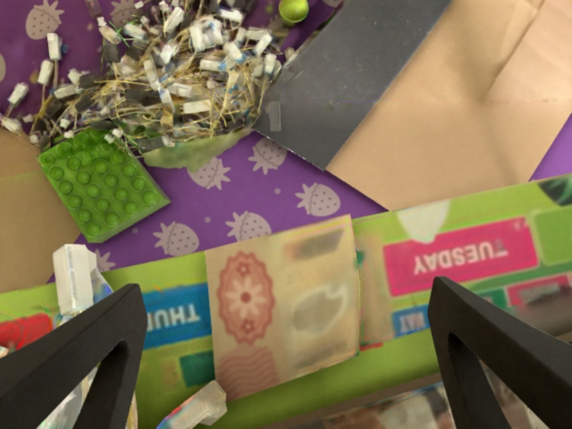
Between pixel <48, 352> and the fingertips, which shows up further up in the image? The fingertips
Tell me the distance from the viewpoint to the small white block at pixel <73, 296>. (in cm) 15.8 cm
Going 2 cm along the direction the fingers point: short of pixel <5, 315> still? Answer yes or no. Yes
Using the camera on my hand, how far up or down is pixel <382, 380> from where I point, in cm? Down by 7.9 cm
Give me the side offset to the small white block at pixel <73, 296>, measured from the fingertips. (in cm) Left by 7.9 cm
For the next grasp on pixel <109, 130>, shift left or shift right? Left
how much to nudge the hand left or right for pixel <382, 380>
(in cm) Right by 4.2 cm
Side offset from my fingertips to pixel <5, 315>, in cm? Left by 12.3 cm
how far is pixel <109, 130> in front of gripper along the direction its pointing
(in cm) 31.6 cm
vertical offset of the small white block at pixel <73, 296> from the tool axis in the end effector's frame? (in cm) Down by 2.8 cm
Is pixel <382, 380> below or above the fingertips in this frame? Below
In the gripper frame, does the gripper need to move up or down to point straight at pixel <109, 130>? Down
